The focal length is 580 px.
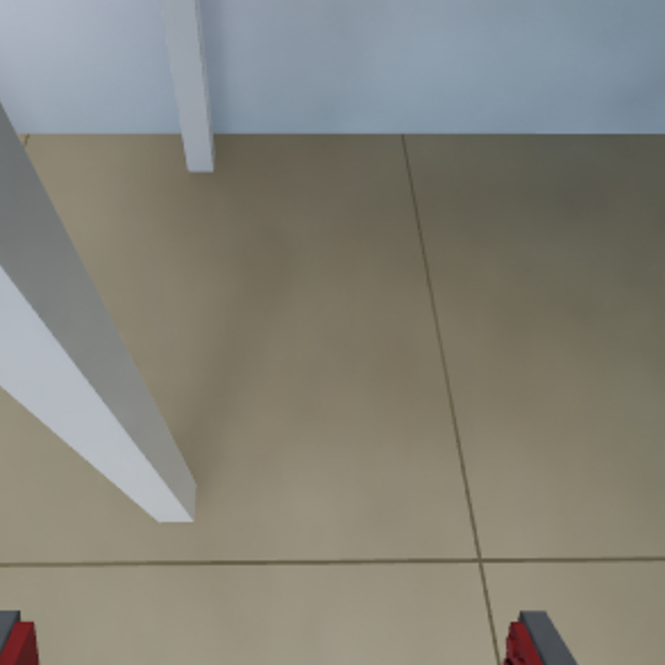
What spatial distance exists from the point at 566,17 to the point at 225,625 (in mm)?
813

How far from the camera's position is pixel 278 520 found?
67.8 cm

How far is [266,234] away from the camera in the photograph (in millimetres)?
813

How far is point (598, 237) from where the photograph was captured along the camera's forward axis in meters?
0.872

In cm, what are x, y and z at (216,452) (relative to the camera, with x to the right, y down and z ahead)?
(-13.9, 12.6, 69.6)

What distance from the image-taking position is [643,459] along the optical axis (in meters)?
0.754

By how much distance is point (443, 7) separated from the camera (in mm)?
696

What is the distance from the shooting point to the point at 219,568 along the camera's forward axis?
2.146ft

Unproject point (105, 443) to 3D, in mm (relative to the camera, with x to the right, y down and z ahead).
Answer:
(-131, 58, 337)

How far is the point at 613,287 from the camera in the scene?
84.1 cm

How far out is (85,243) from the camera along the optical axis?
30.50 inches

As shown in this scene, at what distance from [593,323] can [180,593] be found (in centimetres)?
59.3

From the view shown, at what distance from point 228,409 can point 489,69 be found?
587 millimetres

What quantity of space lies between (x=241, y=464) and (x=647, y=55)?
2.527 feet

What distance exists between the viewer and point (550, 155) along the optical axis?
3.035ft

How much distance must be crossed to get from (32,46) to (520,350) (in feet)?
2.484

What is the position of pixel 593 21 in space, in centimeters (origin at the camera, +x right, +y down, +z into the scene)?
(33.9, -41.6, 74.1)
